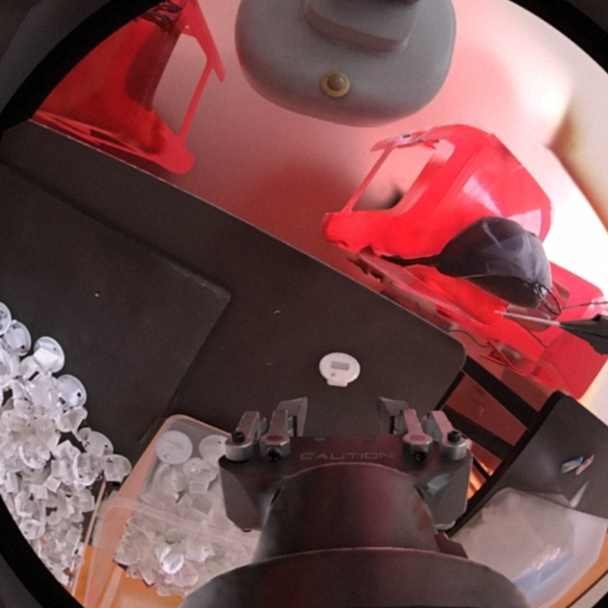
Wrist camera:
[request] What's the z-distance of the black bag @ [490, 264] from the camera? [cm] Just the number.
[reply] 53.1
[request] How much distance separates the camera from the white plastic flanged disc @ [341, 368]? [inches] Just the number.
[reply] 11.7
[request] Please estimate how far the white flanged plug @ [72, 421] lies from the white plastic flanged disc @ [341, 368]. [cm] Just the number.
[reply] 24.8
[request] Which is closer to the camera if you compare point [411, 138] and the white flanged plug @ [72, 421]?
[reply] white flanged plug @ [72, 421]
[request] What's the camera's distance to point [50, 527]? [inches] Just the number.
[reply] 10.1
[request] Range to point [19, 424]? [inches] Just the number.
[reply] 9.3
